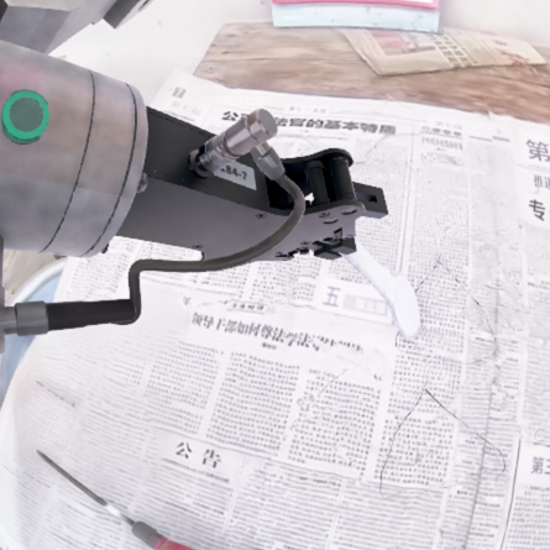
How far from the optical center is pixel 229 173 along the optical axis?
133mm

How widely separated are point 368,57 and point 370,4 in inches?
4.49

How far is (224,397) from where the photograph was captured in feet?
0.93

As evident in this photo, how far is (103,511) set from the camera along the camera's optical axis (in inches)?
9.85

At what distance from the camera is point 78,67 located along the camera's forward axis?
9.2 cm

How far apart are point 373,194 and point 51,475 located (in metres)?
0.31

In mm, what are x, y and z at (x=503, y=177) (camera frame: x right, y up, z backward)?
(227, 99, -356)

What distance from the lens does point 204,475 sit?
0.26 meters

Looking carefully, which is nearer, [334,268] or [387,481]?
[387,481]

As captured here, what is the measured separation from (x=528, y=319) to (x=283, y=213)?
244mm

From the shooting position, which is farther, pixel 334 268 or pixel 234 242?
pixel 334 268

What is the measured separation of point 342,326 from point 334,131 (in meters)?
0.22

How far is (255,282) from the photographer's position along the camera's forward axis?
33.1 cm

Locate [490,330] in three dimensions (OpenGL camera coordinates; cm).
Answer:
(16.6, -4.2, -28.4)

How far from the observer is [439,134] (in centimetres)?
39.4

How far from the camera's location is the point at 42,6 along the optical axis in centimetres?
9.5

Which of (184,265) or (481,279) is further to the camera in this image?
(481,279)
